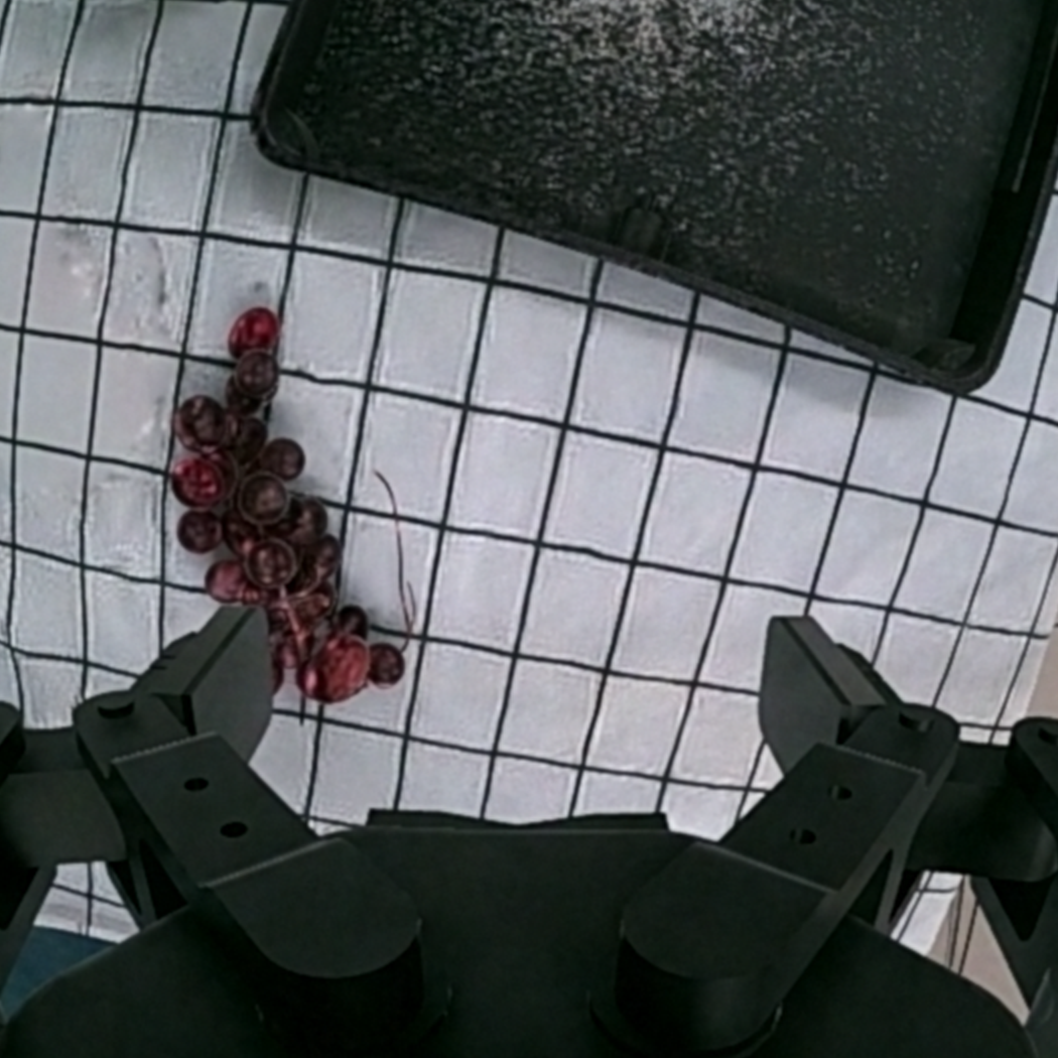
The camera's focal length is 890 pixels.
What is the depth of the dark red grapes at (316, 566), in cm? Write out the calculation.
Actual size ~ 13.0 cm
Edges: (202, 395), (395, 684)
Apparent size = sqrt((395 - 202)**2 + (684 - 395)**2) = 348 px
Depth = focal length * actual size / apparent size = 890 * 13.0 / 348 = 33.2 cm
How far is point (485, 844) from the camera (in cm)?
8.1
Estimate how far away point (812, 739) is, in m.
0.12
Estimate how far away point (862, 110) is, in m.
0.30
